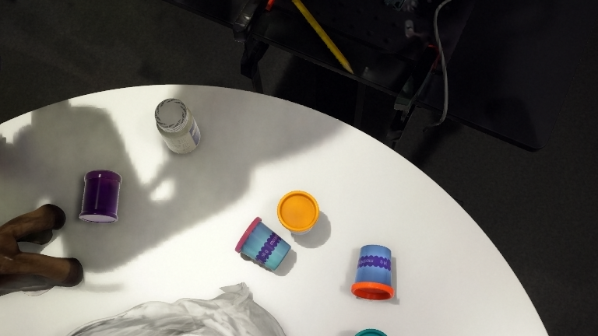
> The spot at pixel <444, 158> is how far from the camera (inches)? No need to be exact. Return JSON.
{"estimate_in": 65}
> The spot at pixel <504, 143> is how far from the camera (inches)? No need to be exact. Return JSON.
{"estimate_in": 65}
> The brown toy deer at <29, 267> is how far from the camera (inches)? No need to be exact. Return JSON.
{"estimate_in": 31}
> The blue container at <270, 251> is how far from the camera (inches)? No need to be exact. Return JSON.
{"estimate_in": 32}
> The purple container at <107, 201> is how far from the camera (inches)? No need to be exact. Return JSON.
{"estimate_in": 33}
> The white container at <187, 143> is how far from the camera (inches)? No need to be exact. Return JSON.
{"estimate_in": 34}
